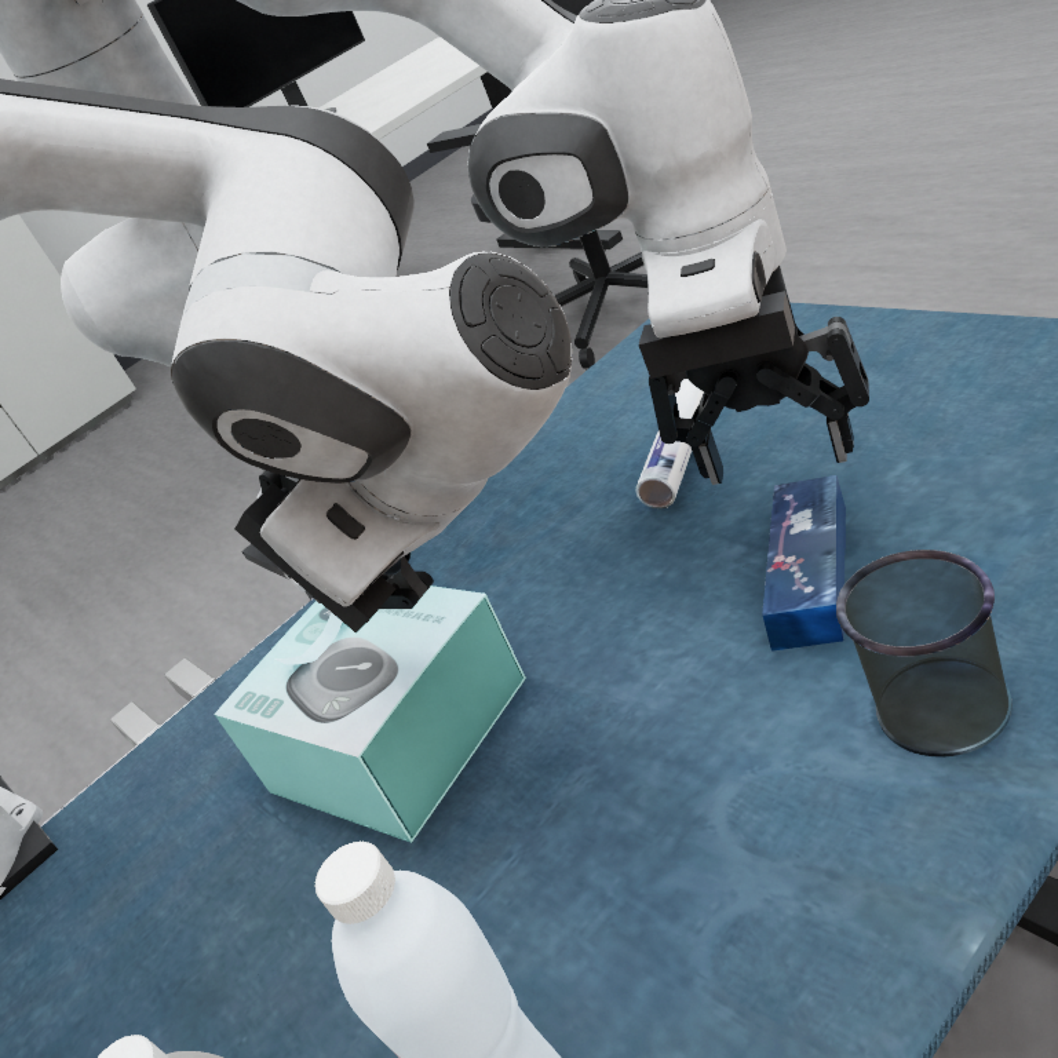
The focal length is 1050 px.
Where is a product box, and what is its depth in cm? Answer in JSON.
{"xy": [404, 729], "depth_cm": 74.7}
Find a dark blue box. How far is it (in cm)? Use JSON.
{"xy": [818, 520], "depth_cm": 81.9}
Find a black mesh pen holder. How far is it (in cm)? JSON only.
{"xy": [942, 657], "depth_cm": 60.6}
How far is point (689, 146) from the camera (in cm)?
60.3
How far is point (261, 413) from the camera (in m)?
0.46
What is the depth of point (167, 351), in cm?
93.3
